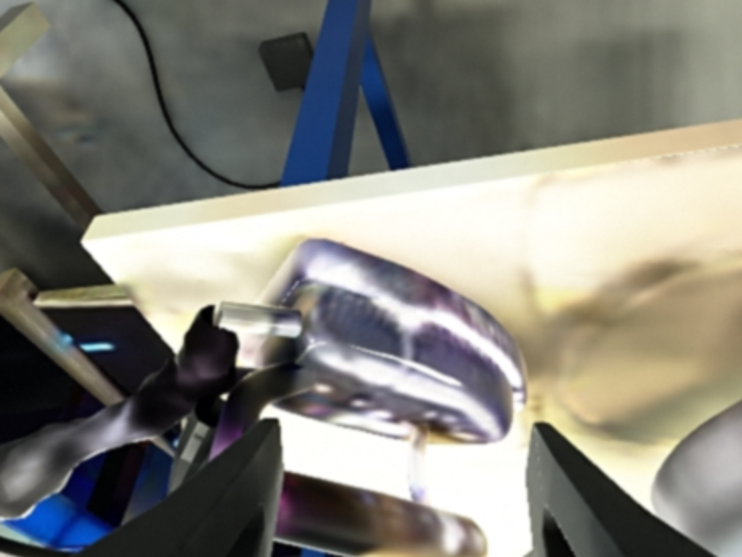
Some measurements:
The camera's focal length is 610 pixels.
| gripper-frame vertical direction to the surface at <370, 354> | down |
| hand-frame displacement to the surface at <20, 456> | 194 mm to the left; 134 mm down; 144 mm forward |
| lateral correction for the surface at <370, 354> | left |
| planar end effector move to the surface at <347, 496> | 32 mm to the left; 137 mm down |
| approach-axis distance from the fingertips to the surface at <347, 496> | 117 mm |
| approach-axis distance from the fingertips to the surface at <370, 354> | 169 mm |
